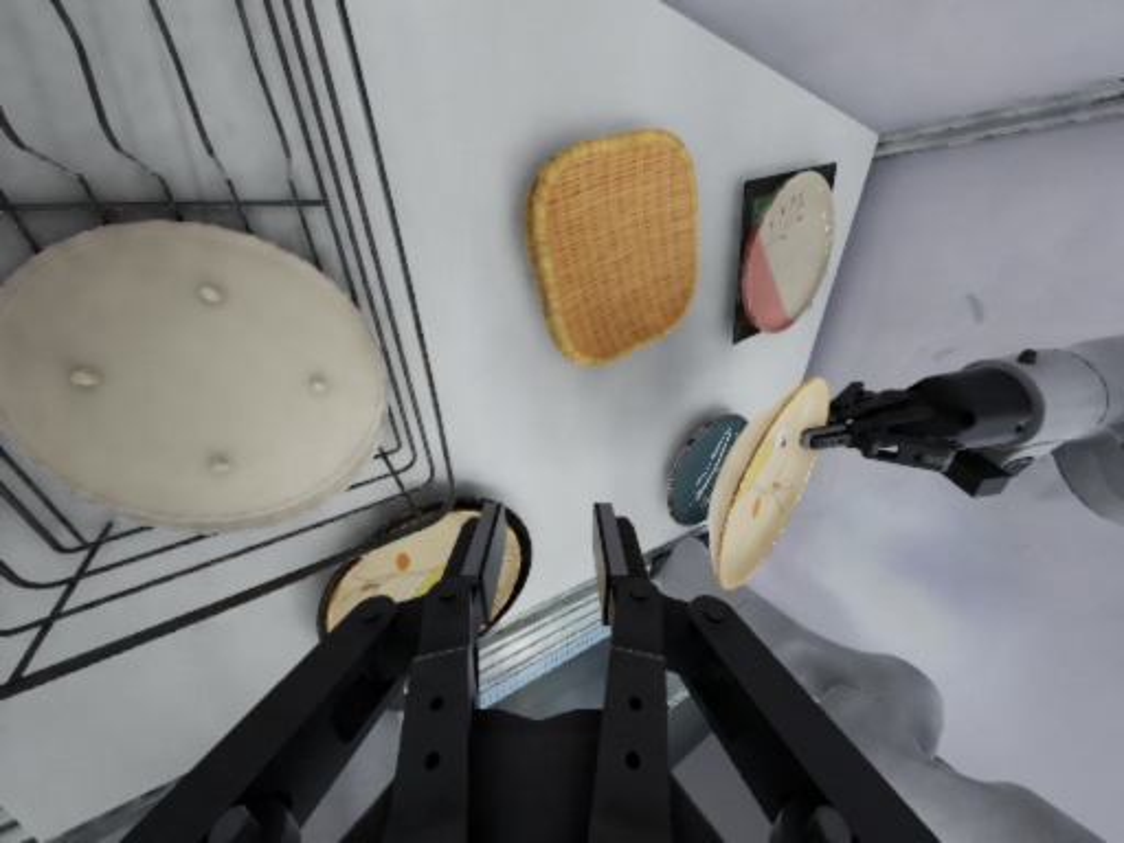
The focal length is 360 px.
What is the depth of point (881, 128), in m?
0.590
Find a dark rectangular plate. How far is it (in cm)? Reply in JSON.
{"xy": [762, 187], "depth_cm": 45.8}
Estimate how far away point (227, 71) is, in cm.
21.6
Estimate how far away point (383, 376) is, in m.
0.266
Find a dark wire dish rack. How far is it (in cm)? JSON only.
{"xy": [23, 681], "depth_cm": 17.7}
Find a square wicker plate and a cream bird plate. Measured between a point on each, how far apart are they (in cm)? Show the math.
Square wicker plate: pixel (628, 233), depth ≈ 37.9 cm
Cream bird plate: pixel (778, 468), depth ≈ 37.5 cm
Difference across the image ≈ 28.8 cm
Depth difference = 37.9 - 37.5 = 0.4 cm
Total distance = √(difference across the image² + depth difference²) = √(28.8² + 0.4²) = 28.8 cm
